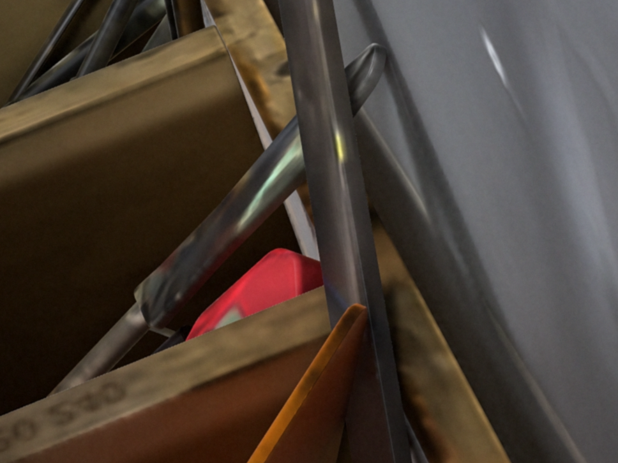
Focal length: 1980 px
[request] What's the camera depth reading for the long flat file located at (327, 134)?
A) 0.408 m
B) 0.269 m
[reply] A) 0.408 m
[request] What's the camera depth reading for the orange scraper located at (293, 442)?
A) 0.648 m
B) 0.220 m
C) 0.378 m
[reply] C) 0.378 m
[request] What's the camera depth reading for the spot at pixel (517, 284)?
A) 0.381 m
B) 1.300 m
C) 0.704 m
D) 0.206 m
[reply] A) 0.381 m
